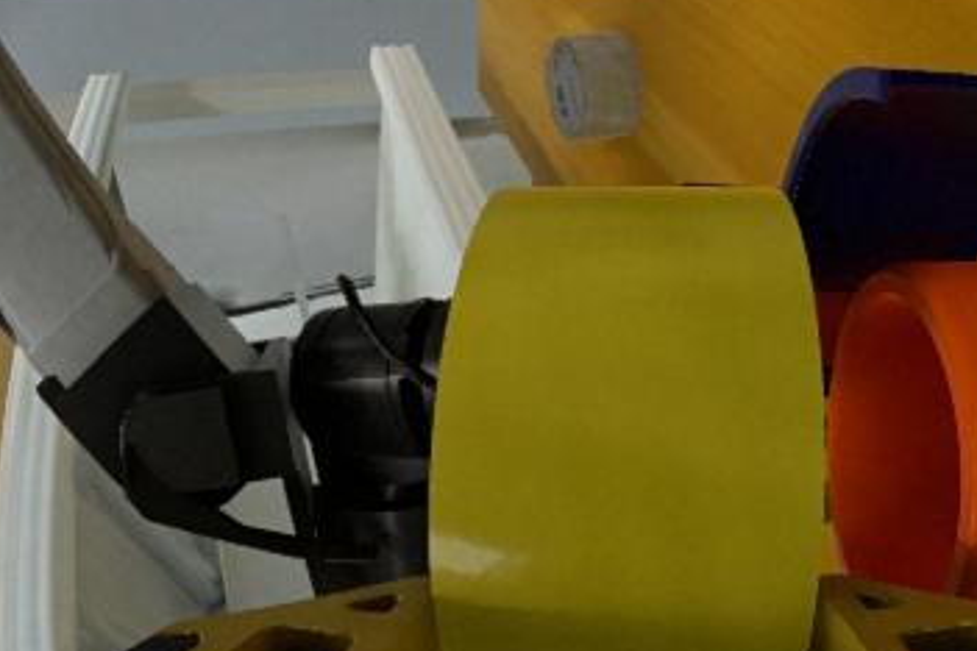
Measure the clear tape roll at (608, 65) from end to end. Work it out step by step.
Real size ≈ 8.2 cm
Edge pixels: (586, 33), (601, 138)
Size in pixels = √((601 − 586)² + (138 − 33)²) = 106 px
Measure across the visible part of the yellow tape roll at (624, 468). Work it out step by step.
Real size ≈ 4.5 cm
Edge pixels: (431, 468), (823, 468)
Size in pixels = 823 − 431 = 392 px
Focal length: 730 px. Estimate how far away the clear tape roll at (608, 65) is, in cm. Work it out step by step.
Depth = focal length × real size / size in pixels = 730 × 8.2 / 106 = 56.5 cm
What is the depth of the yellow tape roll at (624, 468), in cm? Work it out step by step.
Depth = focal length × real size / size in pixels = 730 × 4.5 / 392 = 8.4 cm
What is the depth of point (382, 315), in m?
0.245
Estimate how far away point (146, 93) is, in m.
0.726
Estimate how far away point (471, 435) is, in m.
0.083
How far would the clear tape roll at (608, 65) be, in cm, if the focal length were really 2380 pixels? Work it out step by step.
Depth = focal length × real size / size in pixels = 2380 × 8.2 / 106 = 184.1 cm
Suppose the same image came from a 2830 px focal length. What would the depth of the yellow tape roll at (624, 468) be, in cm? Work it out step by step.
Depth = focal length × real size / size in pixels = 2830 × 4.5 / 392 = 32.5 cm
